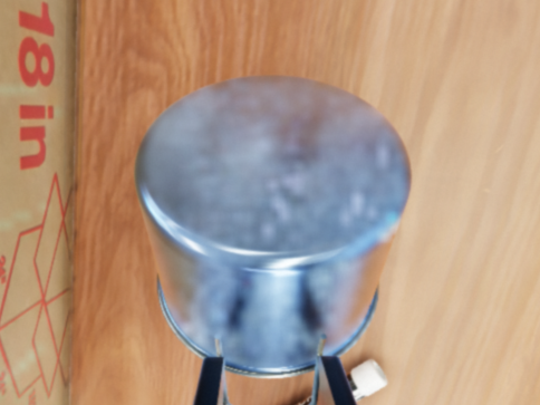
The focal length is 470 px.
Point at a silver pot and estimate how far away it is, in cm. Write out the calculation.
Pixel: (287, 154)
Edges: (140, 208), (379, 278)
Span in the image = √((379 - 140)² + (278 - 208)²) = 249 px
True span ≈ 7.8 cm
Distance from the camera = focal length · true span / span in the image = 470 · 7.8 / 249 = 14.7 cm
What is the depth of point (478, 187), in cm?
25.8
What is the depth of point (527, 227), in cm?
26.1
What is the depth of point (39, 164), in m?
0.263
